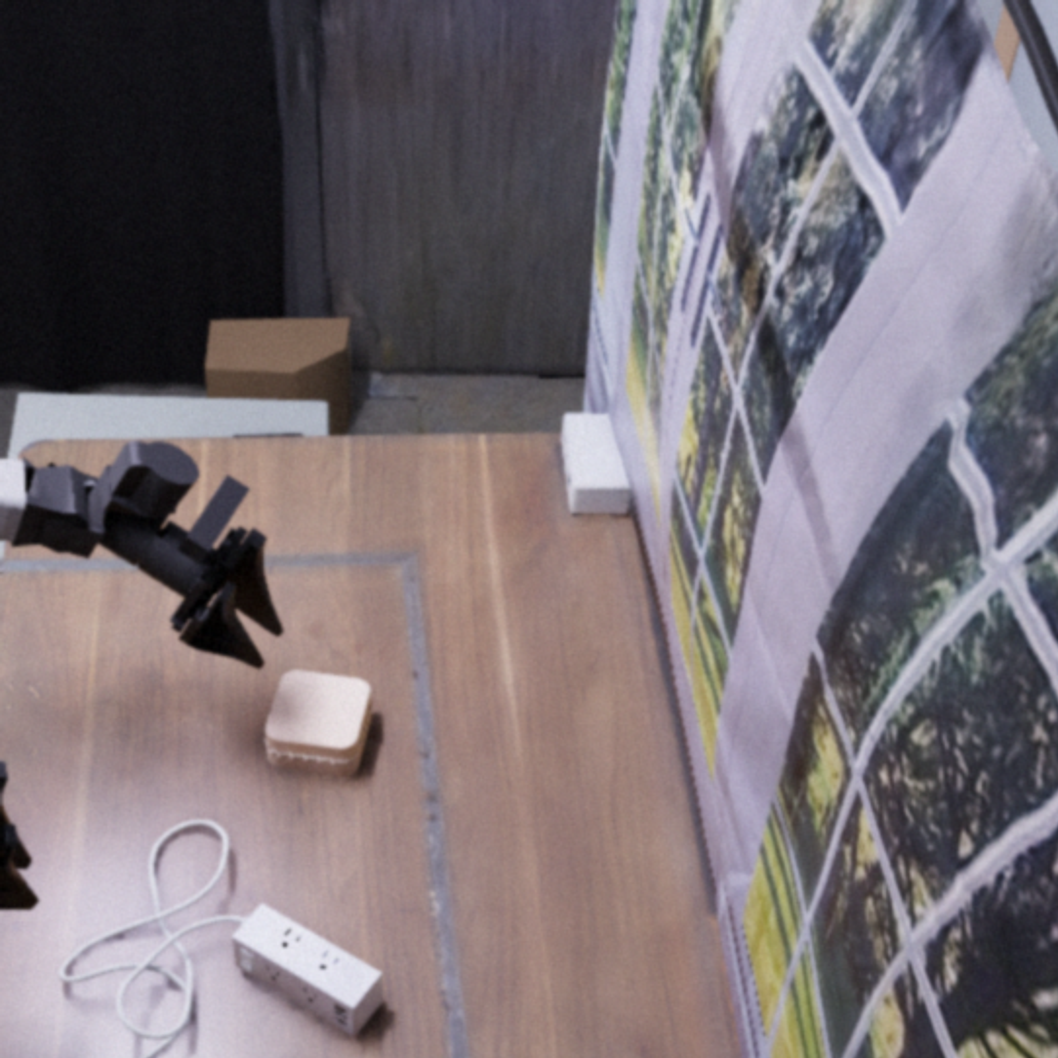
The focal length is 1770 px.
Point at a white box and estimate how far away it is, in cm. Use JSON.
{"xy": [586, 459], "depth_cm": 215.8}
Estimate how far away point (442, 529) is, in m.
2.119
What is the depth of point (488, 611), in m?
2.034
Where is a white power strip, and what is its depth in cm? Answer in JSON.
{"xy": [272, 945], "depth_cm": 165.0}
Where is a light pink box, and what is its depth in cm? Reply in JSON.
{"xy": [336, 713], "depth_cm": 184.8}
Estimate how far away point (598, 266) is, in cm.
219.1
